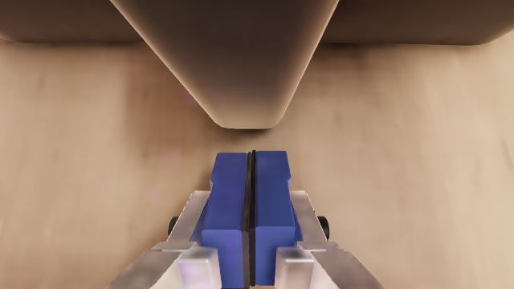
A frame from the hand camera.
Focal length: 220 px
Q: What vertical correction in the tool frame aligns the tool tip with the surface at (385, 39) (m)? Positive means down.
A: -0.042
Q: For a straight-on approach to the surface at (120, 21), what lateral and vertical repositioning does the gripper need first (m)? Use signs: + is right and down.
A: (-0.059, -0.050)
Q: In the left-right direction, how far is the surface at (471, 9) from the fingers (m)? Use signs: + is right.
A: 0.089
Q: What lateral offset separates the surface at (385, 39) from the gripper's fingertips (m)? Count right as positive.
A: 0.067
Q: what's the forward distance to the surface at (471, 9) from the fingertips along the tool axis
Report lengths in m.
A: 0.038
